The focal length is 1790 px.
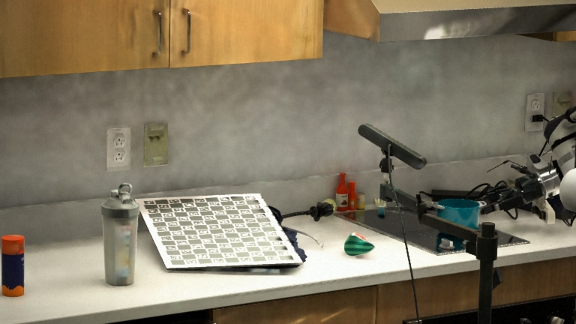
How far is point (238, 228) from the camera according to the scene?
4513 mm

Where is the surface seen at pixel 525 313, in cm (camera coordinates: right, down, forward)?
(61.7, 39.3, 466.2)

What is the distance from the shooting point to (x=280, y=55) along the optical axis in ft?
14.627

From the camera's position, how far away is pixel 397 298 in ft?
14.639

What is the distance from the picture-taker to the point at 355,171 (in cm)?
508.0

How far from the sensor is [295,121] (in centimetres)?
494.1

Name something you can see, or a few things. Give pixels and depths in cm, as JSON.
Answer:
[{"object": "shaker bottle", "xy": [116, 227], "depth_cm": 417.2}, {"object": "flat panel", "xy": [240, 232], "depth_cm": 449.4}, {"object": "red bottle", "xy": [352, 192], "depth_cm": 502.8}, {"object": "orange blue cylindrical container", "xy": [16, 251], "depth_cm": 407.9}]

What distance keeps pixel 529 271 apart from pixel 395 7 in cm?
82.9

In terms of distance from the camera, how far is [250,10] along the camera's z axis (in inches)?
172.77

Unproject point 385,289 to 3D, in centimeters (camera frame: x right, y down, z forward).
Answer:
(24.0, 31.4, 443.7)

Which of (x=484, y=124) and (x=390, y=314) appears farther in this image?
(x=484, y=124)

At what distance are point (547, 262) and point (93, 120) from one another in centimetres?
124.3

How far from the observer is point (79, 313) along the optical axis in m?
3.984

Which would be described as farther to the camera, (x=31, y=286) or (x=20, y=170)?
(x=20, y=170)

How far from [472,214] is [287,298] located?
2.272ft

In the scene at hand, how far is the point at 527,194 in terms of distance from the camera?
15.680 ft

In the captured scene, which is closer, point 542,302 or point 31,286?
point 31,286

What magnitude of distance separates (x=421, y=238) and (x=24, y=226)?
103.6cm
